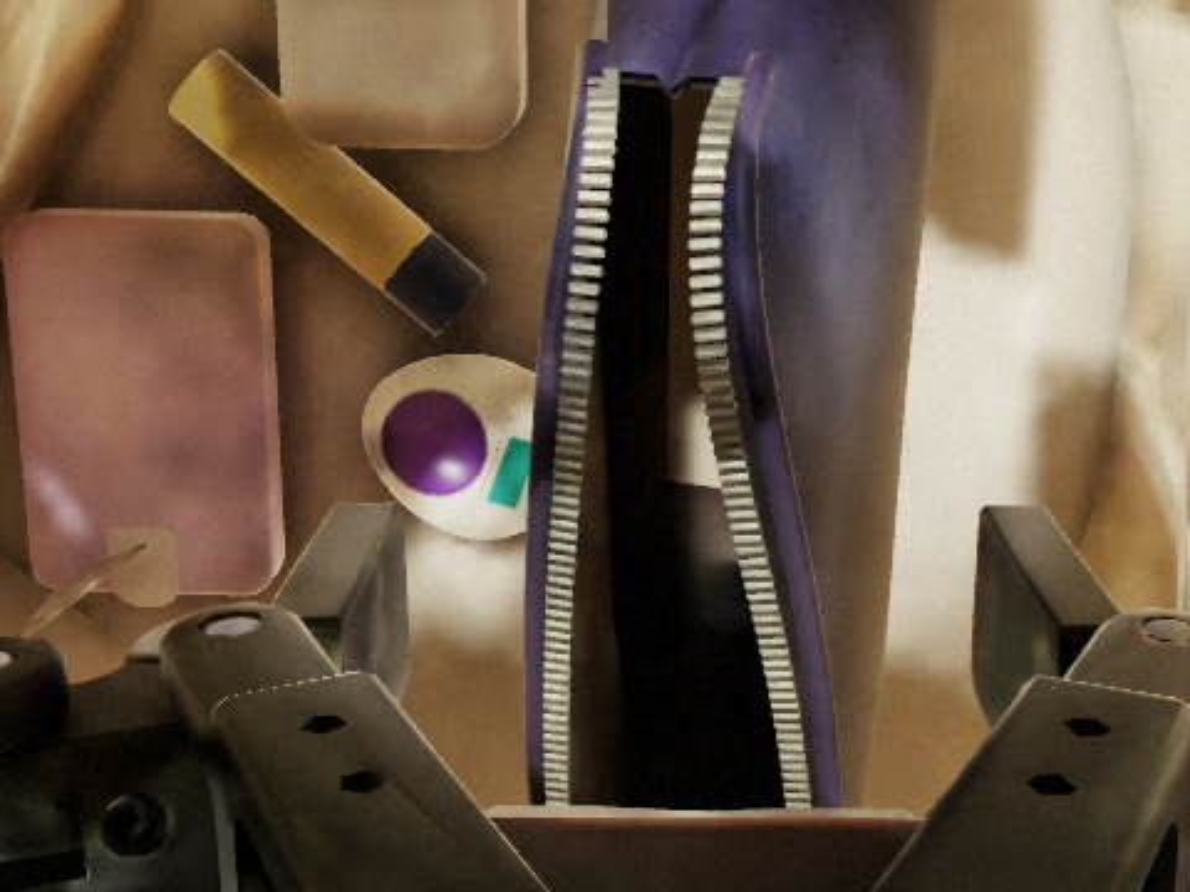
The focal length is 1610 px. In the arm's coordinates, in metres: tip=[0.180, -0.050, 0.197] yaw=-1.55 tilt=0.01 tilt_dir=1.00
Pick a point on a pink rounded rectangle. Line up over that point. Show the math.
Pink rounded rectangle: pixel (120, 320)
Where the gripper would land: (690, 355)
Error right in the picture ≈ -0.111 m
Error up in the picture ≈ 0.003 m
Picture right, in the arm's axes = (cos(yaw), sin(yaw)) = (cos(-1.55), sin(-1.55)) = (0.021, -1.000)
Picture up, in the arm's axes = (-sin(yaw), cos(yaw)) = (1.000, 0.021)
Move = error right · picture right + error up · picture up = -0.111 · (0.021, -1.000) + 0.003 · (1.000, 0.021) = (0.001, 0.111) m
Goal = tip + move = (0.180, -0.050) + (0.001, 0.111) = (0.181, 0.061) m
Length of the move = √(0.001² + 0.111²) = 0.111 m
Lined up to begin with (within 0.02 m)? 0.111 ≥ 0.02, so no
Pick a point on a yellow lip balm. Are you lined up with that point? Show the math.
Yellow lip balm: pixel (281, 164)
Where the gripper would land: (690, 355)
Error right in the picture ≈ -0.078 m
Error up in the picture ≈ 0.034 m
Picture right, in the arm's axes = (cos(yaw), sin(yaw)) = (cos(-1.55), sin(-1.55)) = (0.021, -1.000)
Picture up, in the arm's axes = (-sin(yaw), cos(yaw)) = (1.000, 0.021)
Move = error right · picture right + error up · picture up = -0.078 · (0.021, -1.000) + 0.034 · (1.000, 0.021) = (0.032, 0.079) m
Goal = tip + move = (0.180, -0.050) + (0.032, 0.079) = (0.212, 0.029) m
Length of the move = √(0.032² + 0.079²) = 0.085 m
Lined up (within 0.02 m)? 0.085 ≥ 0.02, so no
